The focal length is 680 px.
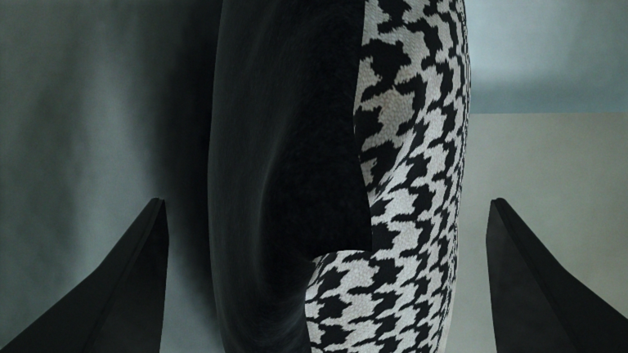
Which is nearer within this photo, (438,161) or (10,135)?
(10,135)

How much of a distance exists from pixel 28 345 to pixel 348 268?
11.5cm

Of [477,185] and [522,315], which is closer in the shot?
[522,315]

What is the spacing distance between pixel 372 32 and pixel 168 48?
0.139 meters

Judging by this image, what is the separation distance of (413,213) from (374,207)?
0.026 m

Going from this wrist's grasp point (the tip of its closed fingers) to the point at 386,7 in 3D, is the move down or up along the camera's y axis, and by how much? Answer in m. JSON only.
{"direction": "up", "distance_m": 0.053}

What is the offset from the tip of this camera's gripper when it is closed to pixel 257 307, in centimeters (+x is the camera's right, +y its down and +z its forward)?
(-1.8, 2.4, 2.2)

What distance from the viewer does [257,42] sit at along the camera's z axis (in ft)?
0.657

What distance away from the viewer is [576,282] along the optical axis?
0.123m

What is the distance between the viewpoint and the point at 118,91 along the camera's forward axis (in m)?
0.228

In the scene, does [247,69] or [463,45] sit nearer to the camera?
[247,69]

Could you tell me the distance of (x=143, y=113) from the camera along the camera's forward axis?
250mm

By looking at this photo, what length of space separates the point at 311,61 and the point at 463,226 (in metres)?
0.702

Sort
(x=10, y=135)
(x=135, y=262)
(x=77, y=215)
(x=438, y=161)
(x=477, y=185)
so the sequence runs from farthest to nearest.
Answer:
(x=477, y=185) → (x=438, y=161) → (x=77, y=215) → (x=10, y=135) → (x=135, y=262)

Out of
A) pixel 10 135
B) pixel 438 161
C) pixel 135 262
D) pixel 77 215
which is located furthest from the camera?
pixel 438 161

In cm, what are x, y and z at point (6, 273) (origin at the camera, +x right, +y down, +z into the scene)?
(-7.4, 2.3, 16.2)

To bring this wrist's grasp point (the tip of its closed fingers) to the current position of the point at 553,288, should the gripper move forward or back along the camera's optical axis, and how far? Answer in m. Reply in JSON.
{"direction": "back", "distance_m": 0.033}

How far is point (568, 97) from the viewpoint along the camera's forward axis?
0.856 m

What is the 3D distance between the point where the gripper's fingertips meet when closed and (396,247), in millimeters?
70

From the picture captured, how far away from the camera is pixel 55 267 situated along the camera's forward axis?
7.31 inches

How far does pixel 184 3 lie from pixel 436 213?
0.485ft

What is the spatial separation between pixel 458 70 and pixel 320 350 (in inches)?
4.13

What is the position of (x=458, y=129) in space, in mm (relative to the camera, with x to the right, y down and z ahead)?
(49, -16, 230)

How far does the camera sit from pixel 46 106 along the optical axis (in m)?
0.181

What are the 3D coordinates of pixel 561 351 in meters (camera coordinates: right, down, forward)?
(0.042, 0.030, 0.114)

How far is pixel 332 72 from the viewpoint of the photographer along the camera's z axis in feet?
0.492

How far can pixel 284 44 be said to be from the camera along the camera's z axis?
175 mm
